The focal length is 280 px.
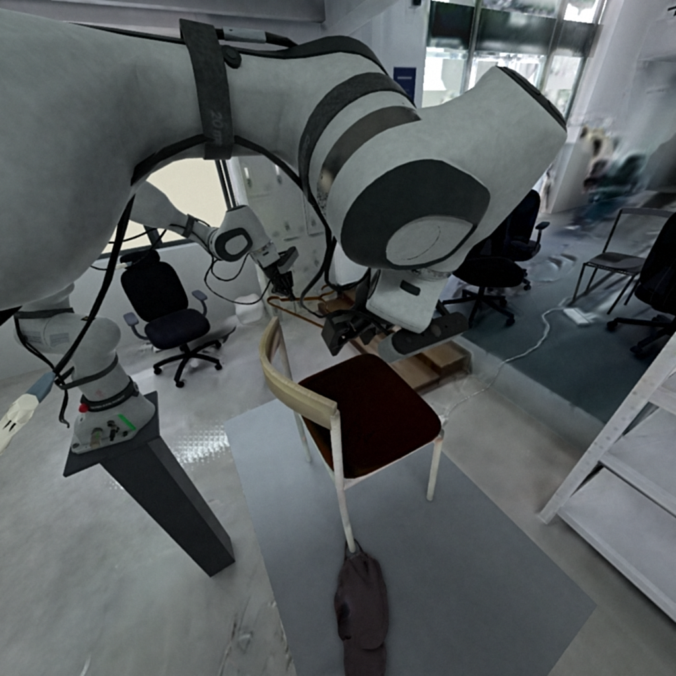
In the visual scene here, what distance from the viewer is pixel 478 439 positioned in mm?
2018

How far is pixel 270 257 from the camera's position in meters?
0.887

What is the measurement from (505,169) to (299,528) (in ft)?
3.637

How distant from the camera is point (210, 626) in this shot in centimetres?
130.9

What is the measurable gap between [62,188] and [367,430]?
0.744 m

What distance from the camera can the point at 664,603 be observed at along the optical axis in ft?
3.768

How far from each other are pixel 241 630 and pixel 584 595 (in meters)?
1.390

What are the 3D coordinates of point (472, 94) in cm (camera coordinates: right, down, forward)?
(8.5, -15.4, 17.7)

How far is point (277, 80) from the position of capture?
19.4cm

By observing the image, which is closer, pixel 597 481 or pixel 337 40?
pixel 337 40

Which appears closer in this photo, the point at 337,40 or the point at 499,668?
the point at 337,40

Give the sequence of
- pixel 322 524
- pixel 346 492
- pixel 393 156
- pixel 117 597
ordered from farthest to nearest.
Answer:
pixel 117 597 > pixel 346 492 > pixel 322 524 > pixel 393 156

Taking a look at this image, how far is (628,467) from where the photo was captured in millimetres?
1129

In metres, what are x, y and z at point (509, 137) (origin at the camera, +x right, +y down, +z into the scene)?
(0.108, -0.126, 0.176)

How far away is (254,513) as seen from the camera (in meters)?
1.003

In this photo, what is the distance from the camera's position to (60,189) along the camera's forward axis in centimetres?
11.2

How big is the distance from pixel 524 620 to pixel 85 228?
1.178 m
